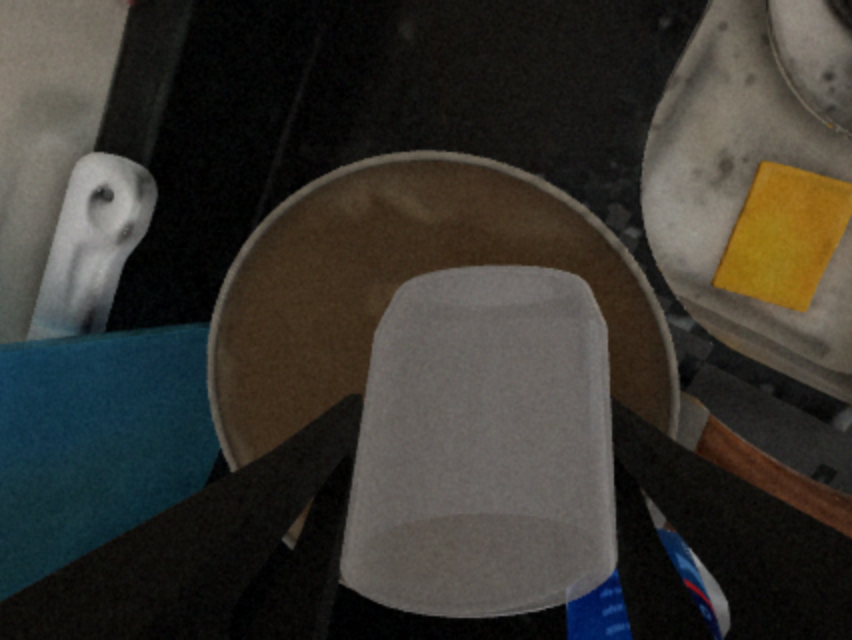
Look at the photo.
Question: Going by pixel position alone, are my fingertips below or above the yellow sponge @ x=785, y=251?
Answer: below

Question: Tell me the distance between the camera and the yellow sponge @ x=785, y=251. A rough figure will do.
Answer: 36cm

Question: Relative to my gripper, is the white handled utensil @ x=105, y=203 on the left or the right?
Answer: left

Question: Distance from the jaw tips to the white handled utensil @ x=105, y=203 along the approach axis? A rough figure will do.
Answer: 8cm

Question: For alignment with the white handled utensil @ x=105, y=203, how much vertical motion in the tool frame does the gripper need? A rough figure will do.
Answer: up by 3cm

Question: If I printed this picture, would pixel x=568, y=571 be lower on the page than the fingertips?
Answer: yes

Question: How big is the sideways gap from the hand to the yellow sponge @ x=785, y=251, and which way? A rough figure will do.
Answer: right by 25cm

